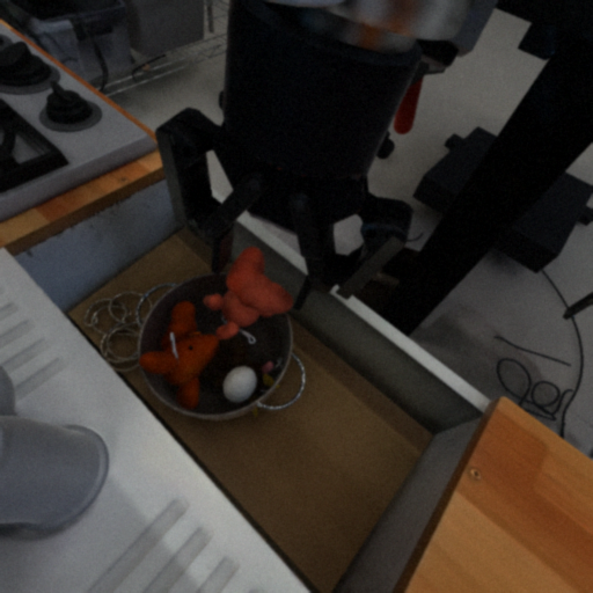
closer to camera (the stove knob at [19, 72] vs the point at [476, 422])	the point at [476, 422]
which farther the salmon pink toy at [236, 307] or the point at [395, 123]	the point at [395, 123]
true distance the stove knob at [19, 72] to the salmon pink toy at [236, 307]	0.302m
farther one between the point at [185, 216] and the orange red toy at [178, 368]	the orange red toy at [178, 368]
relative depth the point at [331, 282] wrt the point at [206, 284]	-0.071m
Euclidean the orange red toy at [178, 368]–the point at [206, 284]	0.077m
